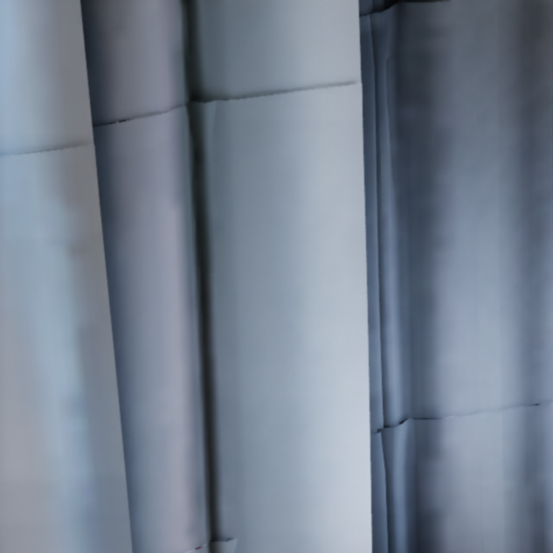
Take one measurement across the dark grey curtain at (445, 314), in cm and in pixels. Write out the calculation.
Real size ≈ 11.5 cm
Endpoints: (380, 315), (552, 314)
Apparent size = √((552 − 380)² + (315 − 314)²) = 172 px
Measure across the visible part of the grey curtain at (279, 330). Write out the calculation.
Real size ≈ 9.9 cm
Endpoints: (204, 332), (367, 328)
Apparent size = √((367 − 204)² + (332 − 328)²) = 163 px
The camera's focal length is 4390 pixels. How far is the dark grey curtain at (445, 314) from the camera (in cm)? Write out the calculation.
Distance from the camera = focal length × real size / apparent size = 4390 × 11.5 / 172 = 293.5 cm
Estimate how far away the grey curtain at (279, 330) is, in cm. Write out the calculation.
Distance from the camera = focal length × real size / apparent size = 4390 × 9.9 / 163 = 266.6 cm
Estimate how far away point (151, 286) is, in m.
2.592
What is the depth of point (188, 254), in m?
2.594
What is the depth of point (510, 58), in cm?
268.4
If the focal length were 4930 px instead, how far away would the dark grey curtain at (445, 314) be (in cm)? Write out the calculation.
Distance from the camera = focal length × real size / apparent size = 4930 × 11.5 / 172 = 329.6 cm
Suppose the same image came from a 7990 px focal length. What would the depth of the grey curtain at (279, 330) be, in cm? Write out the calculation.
Distance from the camera = focal length × real size / apparent size = 7990 × 9.9 / 163 = 485.3 cm
